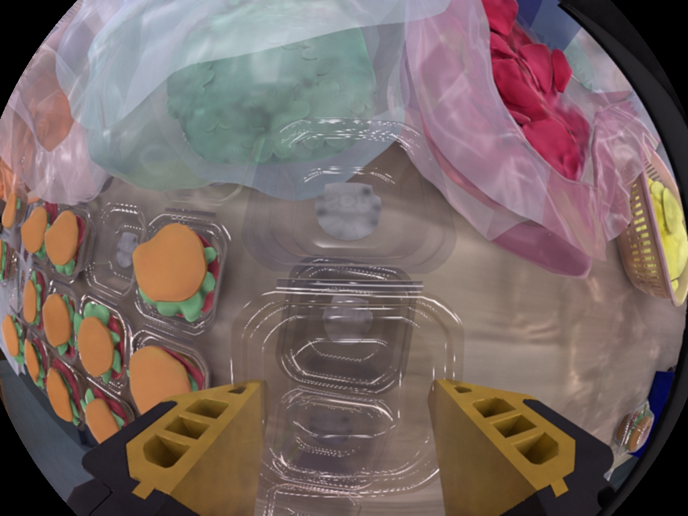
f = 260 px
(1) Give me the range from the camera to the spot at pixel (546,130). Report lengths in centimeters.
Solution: about 15.3 centimetres
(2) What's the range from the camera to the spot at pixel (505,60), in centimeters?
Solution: about 15.3 centimetres
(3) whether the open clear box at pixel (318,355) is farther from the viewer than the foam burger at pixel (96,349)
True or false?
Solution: false
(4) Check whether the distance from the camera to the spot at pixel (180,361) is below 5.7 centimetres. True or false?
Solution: false
